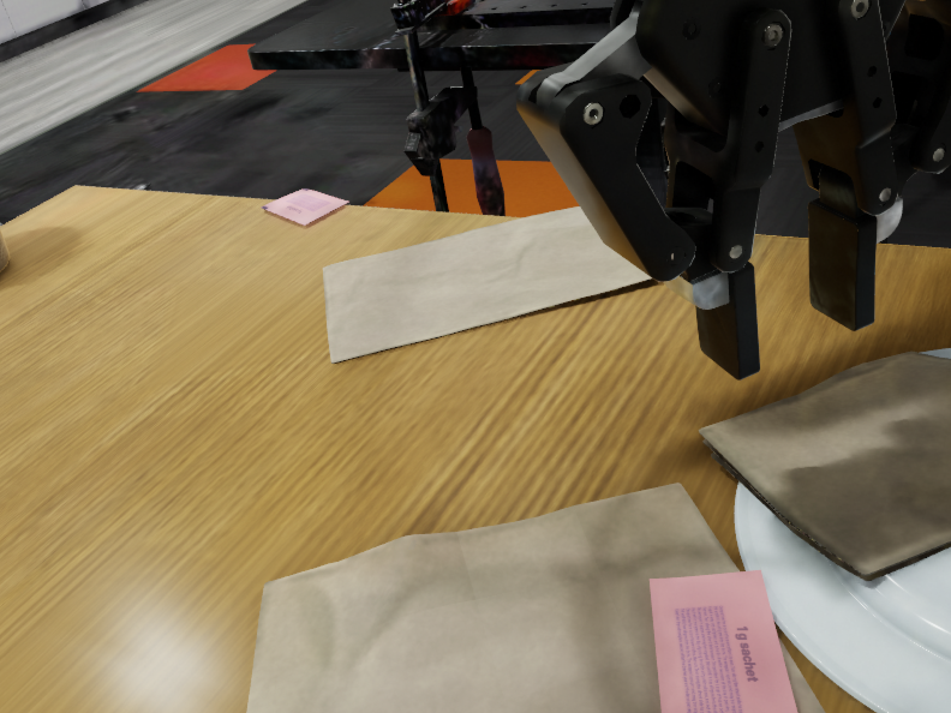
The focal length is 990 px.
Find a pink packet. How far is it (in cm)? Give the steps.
Position in the image: (727, 694)
Opposite edges: (658, 672), (783, 661)
Span in pixels = sqrt((783 - 658)^2 + (672 - 661)^2) = 125 px
True span: about 3.5 cm
Depth = focal length * true span / span in pixels = 990 * 3.5 / 125 = 27.7 cm
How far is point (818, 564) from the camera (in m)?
0.299
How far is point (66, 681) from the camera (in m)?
0.322
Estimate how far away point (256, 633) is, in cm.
32.5
